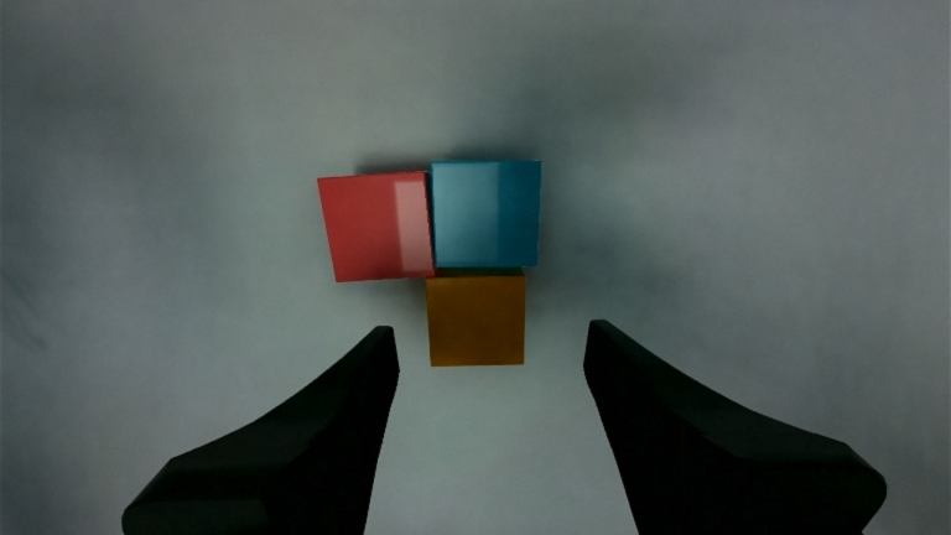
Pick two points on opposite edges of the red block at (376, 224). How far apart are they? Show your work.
Physical size ~ 4.0 cm
Edges: (374, 174), (380, 279)
Size in pixels = sqrt((380 - 374)**2 + (279 - 174)**2) = 105 px
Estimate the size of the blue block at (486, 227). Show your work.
Physical size ~ 4.0 cm
Edges: (486, 160), (486, 267)
Size in pixels = 267 - 160 = 107 px
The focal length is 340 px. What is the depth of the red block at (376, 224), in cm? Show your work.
Depth = focal length * physical size / size in pixels = 340 * 4.0 / 105 = 13.0 cm
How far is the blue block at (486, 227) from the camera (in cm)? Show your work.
Depth = focal length * physical size / size in pixels = 340 * 4.0 / 107 = 12.7 cm
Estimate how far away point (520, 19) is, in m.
0.146
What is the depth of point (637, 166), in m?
0.162
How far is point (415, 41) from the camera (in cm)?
14.8
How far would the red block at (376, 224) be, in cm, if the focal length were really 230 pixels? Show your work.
Depth = focal length * physical size / size in pixels = 230 * 4.0 / 105 = 8.8 cm
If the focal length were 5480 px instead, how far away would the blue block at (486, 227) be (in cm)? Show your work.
Depth = focal length * physical size / size in pixels = 5480 * 4.0 / 107 = 204.9 cm
